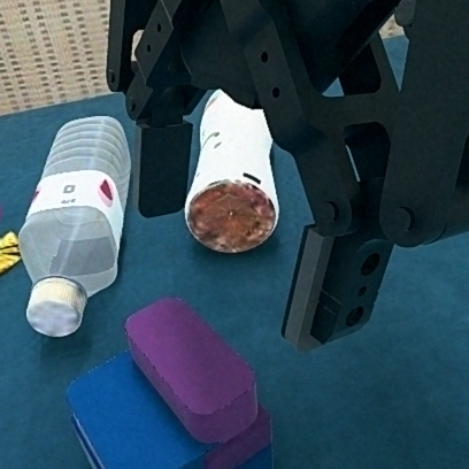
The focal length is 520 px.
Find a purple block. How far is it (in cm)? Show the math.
Position in the image: (178, 359)
Opposite edges: (155, 302), (248, 457)
Span in the image = √((248 − 155)² + (457 − 302)²) = 181 px
Physical span ≈ 7.3 cm
Distance = focal length × physical span ÷ span in the image = 520 × 7.3 ÷ 181 = 21.0 cm
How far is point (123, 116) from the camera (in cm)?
59.9
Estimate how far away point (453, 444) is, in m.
0.237
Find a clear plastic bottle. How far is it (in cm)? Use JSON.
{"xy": [91, 199], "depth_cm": 34.7}
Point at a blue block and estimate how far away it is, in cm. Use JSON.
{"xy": [121, 398], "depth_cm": 21.4}
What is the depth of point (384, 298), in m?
0.314
